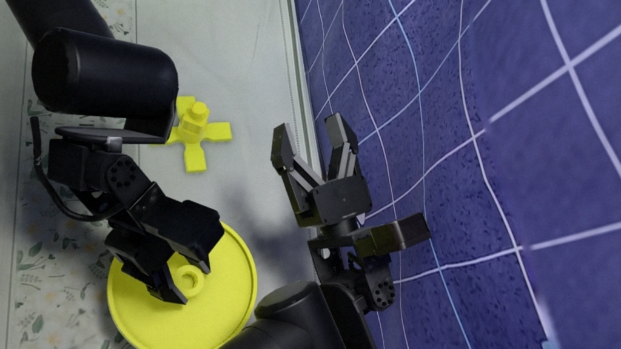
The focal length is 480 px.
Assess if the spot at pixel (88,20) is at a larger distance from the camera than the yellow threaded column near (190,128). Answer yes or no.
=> no
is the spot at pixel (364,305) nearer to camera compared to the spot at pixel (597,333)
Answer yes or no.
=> no
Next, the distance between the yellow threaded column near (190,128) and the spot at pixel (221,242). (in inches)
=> about 7.0 inches
